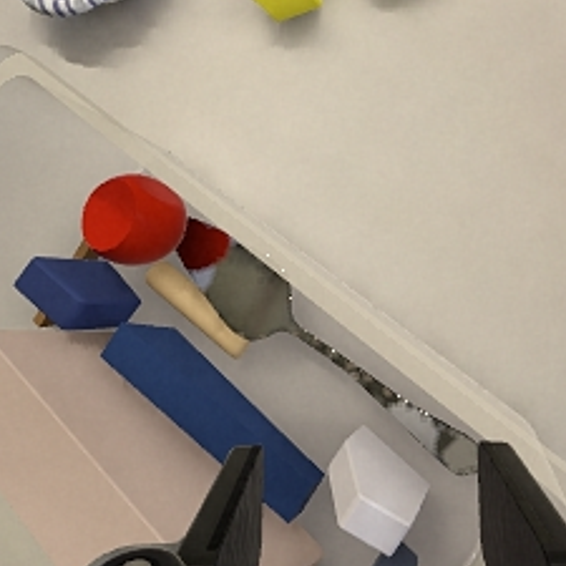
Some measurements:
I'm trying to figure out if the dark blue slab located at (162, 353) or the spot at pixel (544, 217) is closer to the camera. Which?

The spot at pixel (544, 217)

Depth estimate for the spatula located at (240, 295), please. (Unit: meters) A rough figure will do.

0.30 m

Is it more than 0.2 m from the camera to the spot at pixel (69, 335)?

Yes

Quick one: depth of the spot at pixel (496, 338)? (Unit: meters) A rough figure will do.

0.25 m

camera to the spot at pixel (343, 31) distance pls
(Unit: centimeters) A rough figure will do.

29 cm

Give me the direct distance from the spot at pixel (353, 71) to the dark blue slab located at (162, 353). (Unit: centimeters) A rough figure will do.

20 cm

